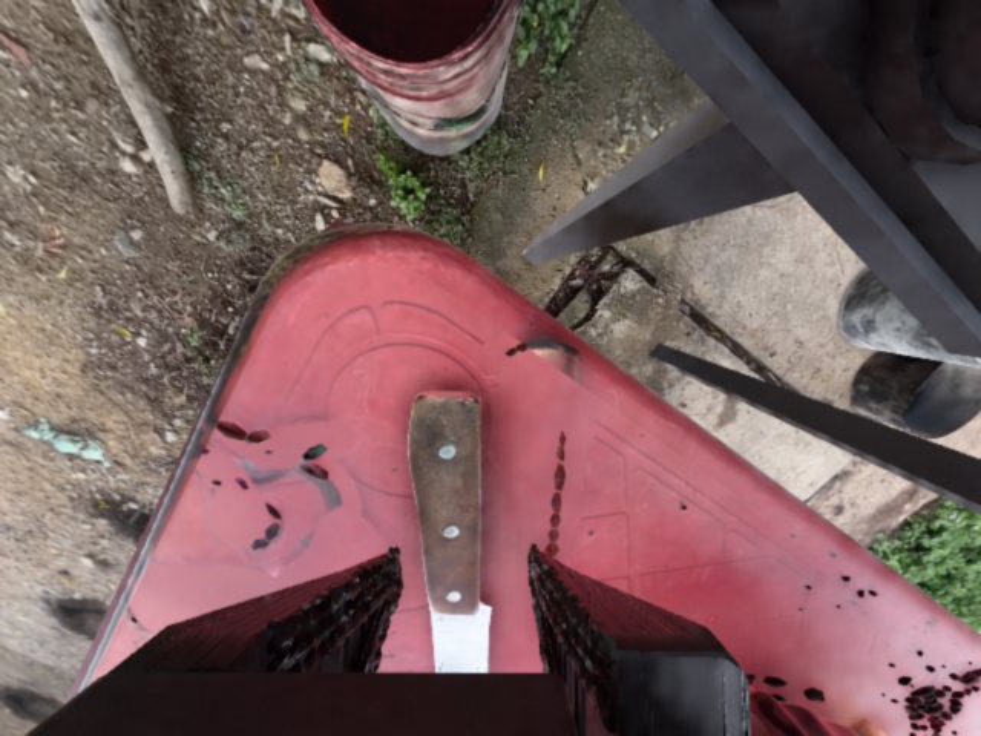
Which way is the spot at (711, 522) from the fingertips, left or right, and how far?
a. left by 4.4 in
b. right by 4.4 in
Answer: b
Relative to the gripper, where exactly is the spot at (233, 574): left/right, above/below, ahead/behind?
a. left by 4.4 in; down by 0.7 in; forward by 0.8 in
b. right by 4.4 in; down by 0.7 in; forward by 0.8 in
Answer: a
how far is the spot at (711, 522) in front of gripper along the direction its pointing
a. 1.5 in
b. 0.7 in
Answer: b
